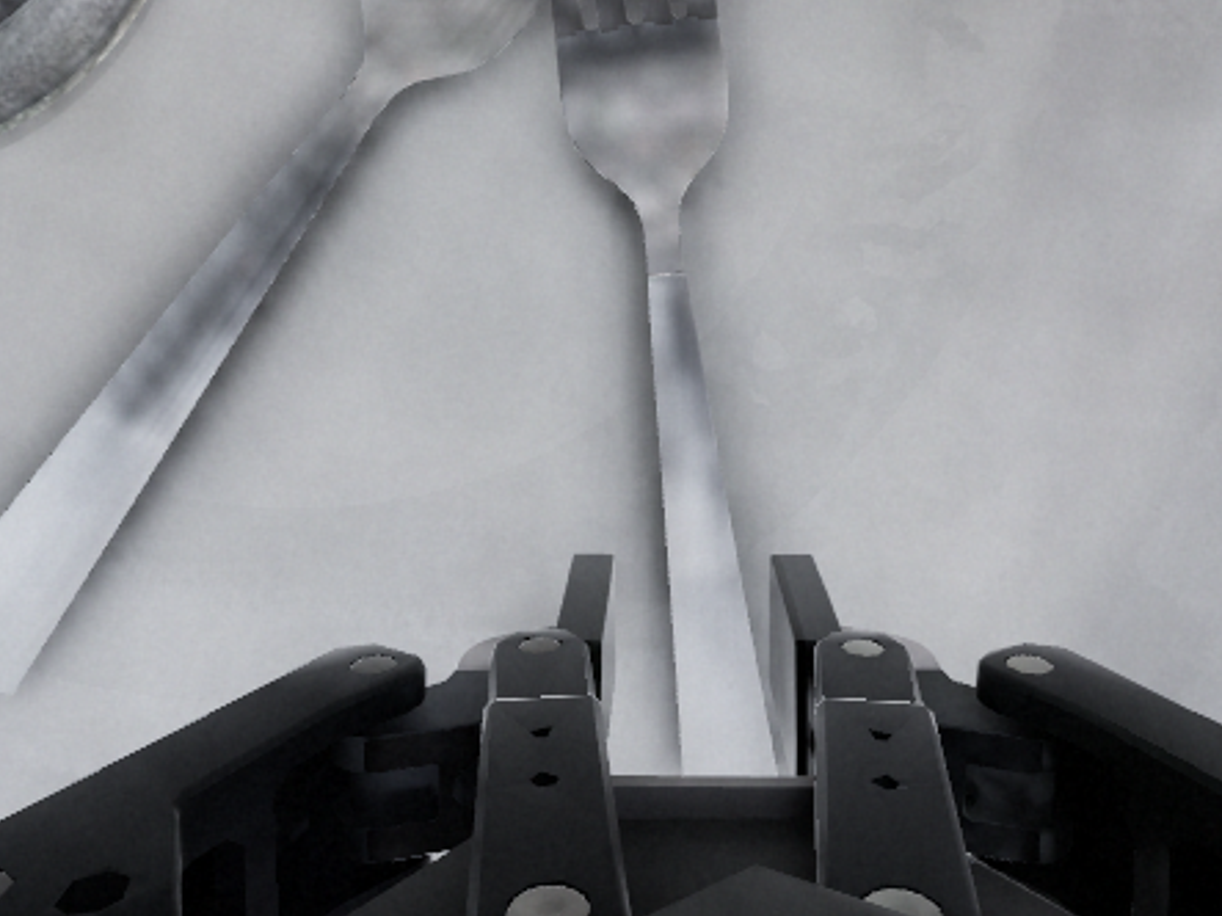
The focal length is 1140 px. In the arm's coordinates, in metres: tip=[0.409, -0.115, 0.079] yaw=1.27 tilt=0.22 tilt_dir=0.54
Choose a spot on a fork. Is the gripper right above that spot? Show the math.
Fork: at (677, 73)
Going straight down, the gripper lands at: (672, 557)
Error right in the image ≈ 0.002 m
Error up in the image ≈ 0.084 m
Image right, in the arm's axes = (cos(yaw), sin(yaw)) = (cos(1.27), sin(1.27)) = (0.296, 0.955)
Image up, in the arm's axes = (-sin(yaw), cos(yaw)) = (-0.955, 0.296)
Move = error right × image right + error up × image up = 0.002 × (0.296, 0.955) + 0.084 × (-0.955, 0.296) = (-0.080, 0.027) m
New position = tip + move = (0.409, -0.115) + (-0.080, 0.027) = (0.329, -0.088) m
Length of the move = √((-0.080)² + 0.027²) = 0.084 m
Lined up (within 0.02 m)? 0.084 ≥ 0.02, so no
